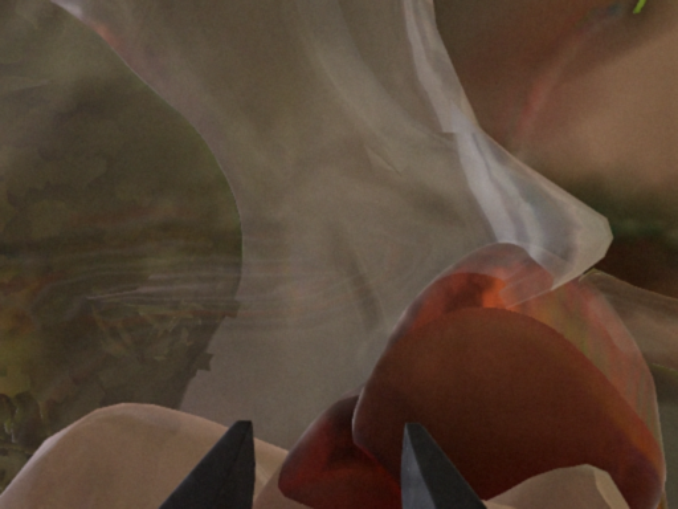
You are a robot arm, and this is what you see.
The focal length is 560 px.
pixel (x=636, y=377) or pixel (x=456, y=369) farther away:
Pixel (x=636, y=377).
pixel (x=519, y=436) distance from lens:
154 mm.
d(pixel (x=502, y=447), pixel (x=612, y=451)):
34 mm.
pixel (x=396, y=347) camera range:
166 mm.
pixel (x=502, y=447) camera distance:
154 mm.
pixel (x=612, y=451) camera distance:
160 mm.
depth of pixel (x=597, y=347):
177 mm.
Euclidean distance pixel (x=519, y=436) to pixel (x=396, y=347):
42 mm.
